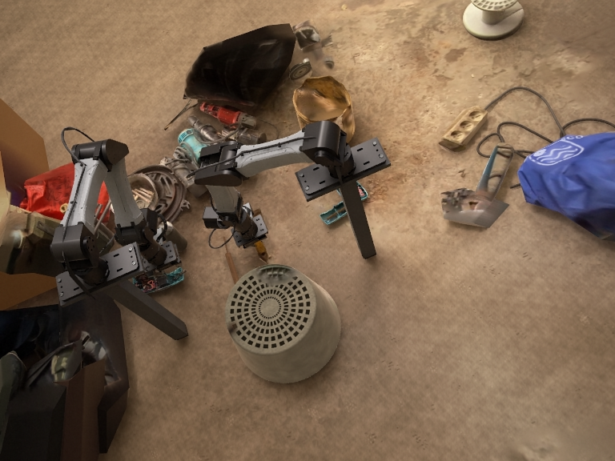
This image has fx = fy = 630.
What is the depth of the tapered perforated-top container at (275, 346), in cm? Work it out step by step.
Physical size: about 33.8 cm
Opposite edges: (256, 268), (310, 375)
Size in pixels = sqrt((310 - 256)^2 + (375 - 268)^2) = 120 px
Distance = focal length * physical size / size in pixels = 630 * 33.8 / 120 = 177.4 cm
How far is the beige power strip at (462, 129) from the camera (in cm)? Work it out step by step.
Physical size: about 17.6 cm
Opposite edges: (447, 151), (479, 106)
Size in pixels = sqrt((479 - 447)^2 + (151 - 106)^2) = 55 px
Distance = focal length * physical size / size in pixels = 630 * 17.6 / 55 = 201.6 cm
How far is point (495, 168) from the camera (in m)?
1.849
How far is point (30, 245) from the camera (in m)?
1.683
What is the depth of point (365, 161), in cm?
143.6
